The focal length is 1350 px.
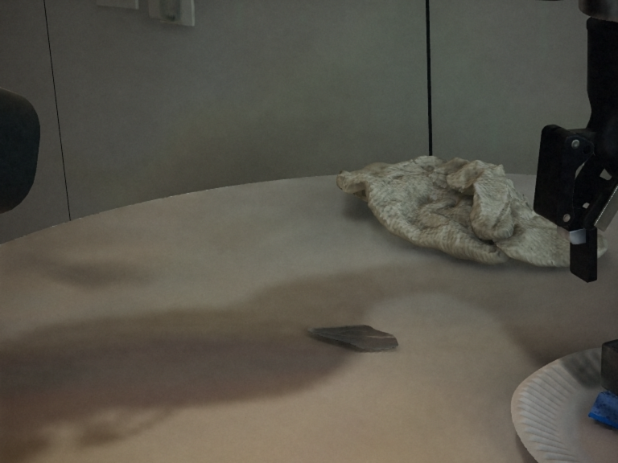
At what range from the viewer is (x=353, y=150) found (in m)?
2.02

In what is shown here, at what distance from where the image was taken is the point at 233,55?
7.123 ft

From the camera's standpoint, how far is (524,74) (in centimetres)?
172.9

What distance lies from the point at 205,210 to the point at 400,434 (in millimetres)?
503

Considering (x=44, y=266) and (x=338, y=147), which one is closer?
(x=44, y=266)

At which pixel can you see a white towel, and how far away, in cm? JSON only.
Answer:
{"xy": [479, 194], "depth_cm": 119.5}

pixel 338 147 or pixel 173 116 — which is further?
pixel 173 116

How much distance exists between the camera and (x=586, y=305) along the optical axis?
108.2 centimetres

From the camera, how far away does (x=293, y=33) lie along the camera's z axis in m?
2.05

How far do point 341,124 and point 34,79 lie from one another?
89.3cm

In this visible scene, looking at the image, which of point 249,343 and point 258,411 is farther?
point 249,343

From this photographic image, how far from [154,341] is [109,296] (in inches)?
4.23

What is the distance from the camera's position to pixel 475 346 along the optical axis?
3.342ft

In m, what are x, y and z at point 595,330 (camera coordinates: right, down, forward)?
(0.220, 0.076, 1.035)

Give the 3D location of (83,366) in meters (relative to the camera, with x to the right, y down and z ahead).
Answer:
(-0.169, 0.102, 1.014)

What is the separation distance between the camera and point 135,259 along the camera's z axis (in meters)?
1.22

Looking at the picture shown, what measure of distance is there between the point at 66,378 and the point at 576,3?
900 millimetres

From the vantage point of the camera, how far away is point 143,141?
243.8cm
